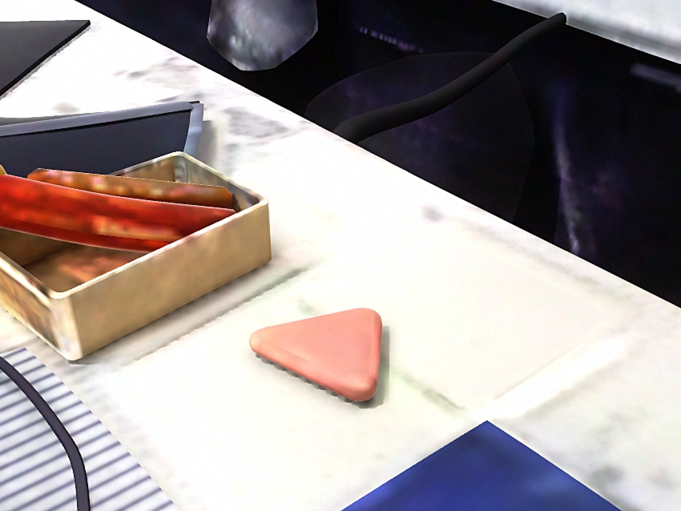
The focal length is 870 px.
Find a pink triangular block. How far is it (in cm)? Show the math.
Pixel: (303, 347)
Edge pixels: (250, 345), (379, 355)
Apparent size = √((379 - 250)² + (355 - 345)²) = 129 px
Real size ≈ 4.0 cm
Depth = focal length · real size / apparent size = 870 · 4.0 / 129 = 27.0 cm
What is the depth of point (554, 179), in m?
1.114
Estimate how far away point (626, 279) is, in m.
1.078
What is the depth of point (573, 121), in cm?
106.7
